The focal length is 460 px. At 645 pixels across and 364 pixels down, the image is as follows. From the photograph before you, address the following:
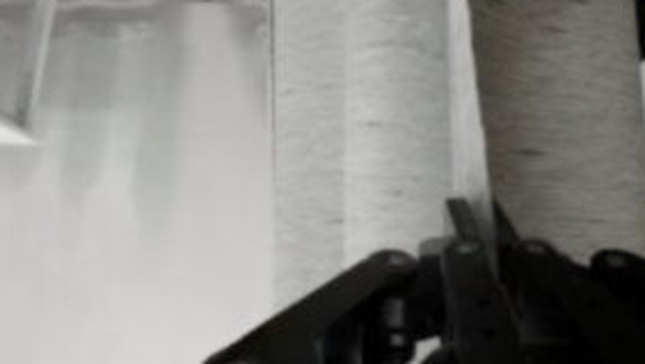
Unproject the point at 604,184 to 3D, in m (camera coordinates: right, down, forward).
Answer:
(0.150, 0.001, 0.226)

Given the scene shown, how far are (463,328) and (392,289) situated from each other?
1.13 inches

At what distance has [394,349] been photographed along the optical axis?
0.12 metres

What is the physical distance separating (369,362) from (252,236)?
2.03 m

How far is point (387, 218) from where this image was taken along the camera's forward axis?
0.26 m

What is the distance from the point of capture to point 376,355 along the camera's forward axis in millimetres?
117

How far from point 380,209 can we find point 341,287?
0.15m

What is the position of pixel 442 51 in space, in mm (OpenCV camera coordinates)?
(76, -81, 272)

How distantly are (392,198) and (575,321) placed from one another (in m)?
0.18

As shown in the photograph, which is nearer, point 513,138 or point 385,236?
point 513,138

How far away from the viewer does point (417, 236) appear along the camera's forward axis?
256mm

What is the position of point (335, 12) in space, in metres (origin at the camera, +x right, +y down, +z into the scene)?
(0.014, -0.157, 0.415)

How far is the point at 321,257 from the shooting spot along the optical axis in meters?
0.38

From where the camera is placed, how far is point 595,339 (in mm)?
78

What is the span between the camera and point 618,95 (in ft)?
0.77

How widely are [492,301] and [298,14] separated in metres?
0.39

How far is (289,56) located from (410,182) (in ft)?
0.71

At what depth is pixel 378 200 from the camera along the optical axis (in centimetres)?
26.0

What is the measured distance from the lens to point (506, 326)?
0.08 meters
